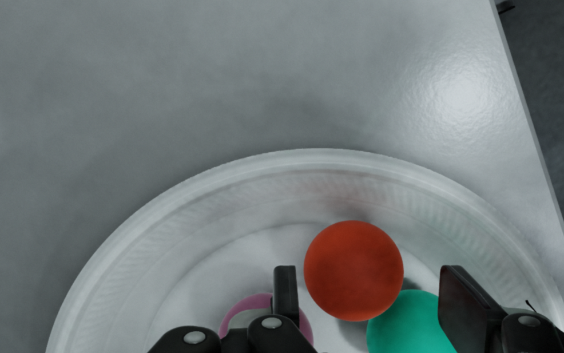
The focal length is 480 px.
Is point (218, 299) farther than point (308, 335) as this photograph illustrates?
Yes

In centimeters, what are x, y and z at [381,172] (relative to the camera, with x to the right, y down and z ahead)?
(3.8, -0.1, 18.3)

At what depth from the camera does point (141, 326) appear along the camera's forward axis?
0.215m

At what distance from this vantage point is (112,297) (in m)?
0.197

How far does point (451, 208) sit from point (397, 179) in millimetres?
26

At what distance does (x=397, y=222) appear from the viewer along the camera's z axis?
0.666 ft

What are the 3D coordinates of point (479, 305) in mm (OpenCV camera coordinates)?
(54, 35, 133)

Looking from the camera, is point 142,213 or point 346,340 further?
point 346,340

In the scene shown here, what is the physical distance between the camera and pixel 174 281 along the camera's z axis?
21.3 centimetres

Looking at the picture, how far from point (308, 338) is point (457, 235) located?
0.073 metres

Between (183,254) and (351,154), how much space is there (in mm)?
82

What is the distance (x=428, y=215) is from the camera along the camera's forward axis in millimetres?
194

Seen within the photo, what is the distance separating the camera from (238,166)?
0.182m

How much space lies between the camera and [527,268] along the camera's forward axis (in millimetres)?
193

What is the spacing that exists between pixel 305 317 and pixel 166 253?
0.207ft

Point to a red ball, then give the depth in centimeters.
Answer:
(341, 270), 17.6 centimeters

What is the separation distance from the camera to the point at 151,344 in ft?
0.724

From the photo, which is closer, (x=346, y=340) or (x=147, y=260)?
(x=147, y=260)
